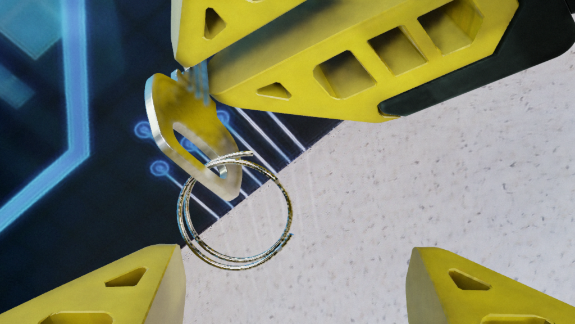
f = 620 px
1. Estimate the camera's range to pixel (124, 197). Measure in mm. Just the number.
576
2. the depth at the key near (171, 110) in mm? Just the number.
110
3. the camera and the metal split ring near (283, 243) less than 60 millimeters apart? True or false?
False.
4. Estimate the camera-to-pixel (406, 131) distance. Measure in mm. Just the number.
530
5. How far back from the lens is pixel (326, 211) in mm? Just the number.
531
